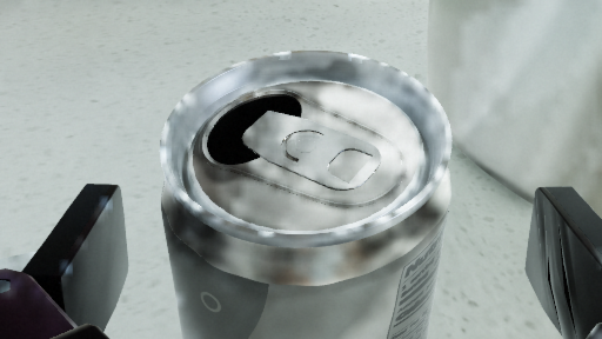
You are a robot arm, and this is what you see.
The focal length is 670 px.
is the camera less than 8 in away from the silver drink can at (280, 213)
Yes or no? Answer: yes
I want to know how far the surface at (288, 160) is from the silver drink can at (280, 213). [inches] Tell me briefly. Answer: Estimated: 0.5 in.
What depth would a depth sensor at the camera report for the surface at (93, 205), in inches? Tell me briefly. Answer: Approximately 4.9 in.
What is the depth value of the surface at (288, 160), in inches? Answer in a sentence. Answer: It's roughly 4.9 in from the lens.
